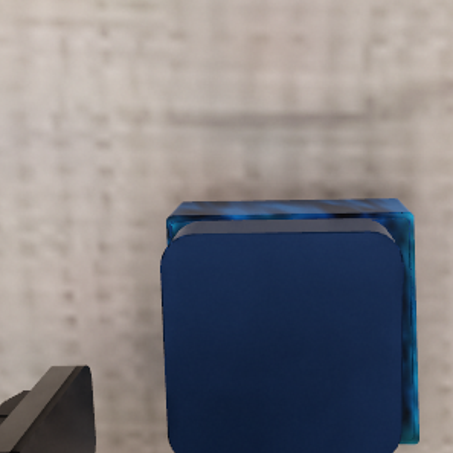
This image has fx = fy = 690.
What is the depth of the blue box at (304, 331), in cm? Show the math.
Physical span ≈ 6.7 cm
Edge pixels: (163, 334), (416, 329)
Span in the image = √((416 - 163)² + (334 - 329)²) = 253 px
Depth = focal length · physical span / span in the image = 690 · 6.7 / 253 = 18.3 cm
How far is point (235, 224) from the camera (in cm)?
17.5
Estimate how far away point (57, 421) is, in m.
0.121
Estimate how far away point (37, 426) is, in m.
0.113
